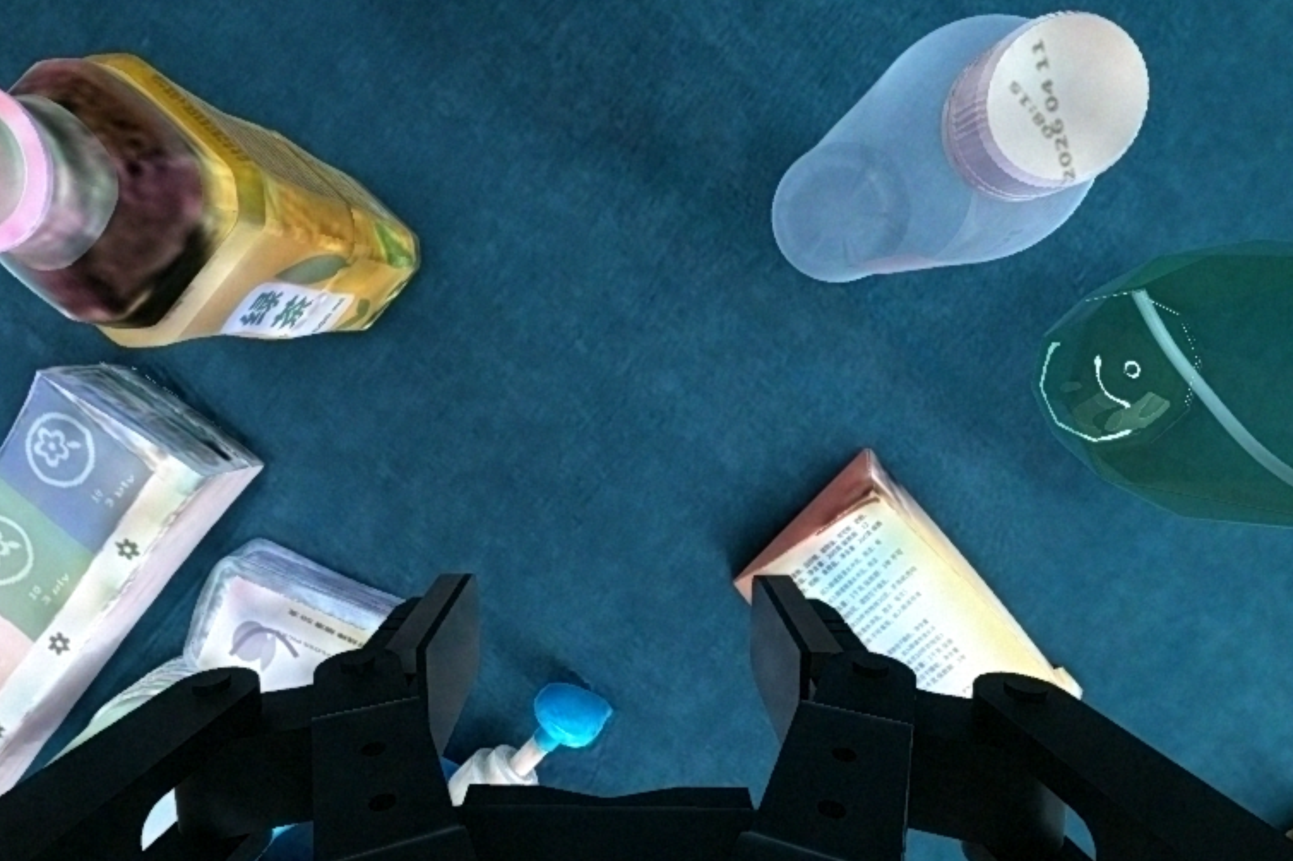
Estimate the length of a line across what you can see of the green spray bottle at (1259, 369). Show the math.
Physical size ≈ 9.0 cm
Endpoints: (1247, 523), (1270, 239)
Size in the image = √((1270 − 1247)² + (523 − 239)²) = 285 px
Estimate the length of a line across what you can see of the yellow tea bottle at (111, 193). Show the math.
Physical size ≈ 6.3 cm
Endpoints: (55, 308), (168, 78)
Size in the image = √((168 − 55)² + (308 − 78)²) = 256 px
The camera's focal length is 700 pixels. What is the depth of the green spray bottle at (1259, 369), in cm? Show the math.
Distance = focal length × physical size ÷ size in the image = 700 × 9.0 ÷ 285 = 22.1 cm
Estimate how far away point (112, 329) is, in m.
0.181
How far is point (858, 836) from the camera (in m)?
0.060
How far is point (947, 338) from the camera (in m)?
0.307
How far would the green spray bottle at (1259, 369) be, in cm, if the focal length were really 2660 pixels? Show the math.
Distance = focal length × physical size ÷ size in the image = 2660 × 9.0 ÷ 285 = 84.0 cm
